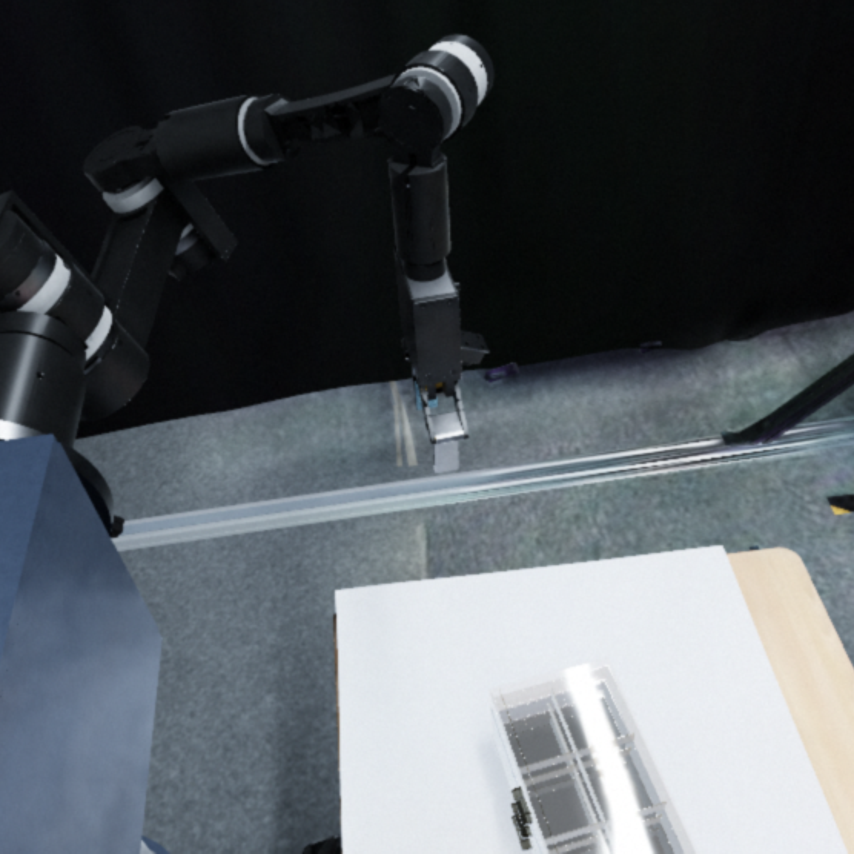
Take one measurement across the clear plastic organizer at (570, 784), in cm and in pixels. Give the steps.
Actual span ≈ 14.3 cm
Edges: (509, 792), (653, 754)
Apparent span = sqrt((653 - 509)^2 + (792 - 754)^2) = 149 px
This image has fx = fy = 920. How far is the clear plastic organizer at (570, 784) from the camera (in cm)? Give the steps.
Depth = focal length * actual span / apparent span = 920 * 14.3 / 149 = 88.3 cm
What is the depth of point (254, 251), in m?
2.015
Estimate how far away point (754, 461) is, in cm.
203.9
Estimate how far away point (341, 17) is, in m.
1.662
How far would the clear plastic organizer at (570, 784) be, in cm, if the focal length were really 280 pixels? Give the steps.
Depth = focal length * actual span / apparent span = 280 * 14.3 / 149 = 26.9 cm
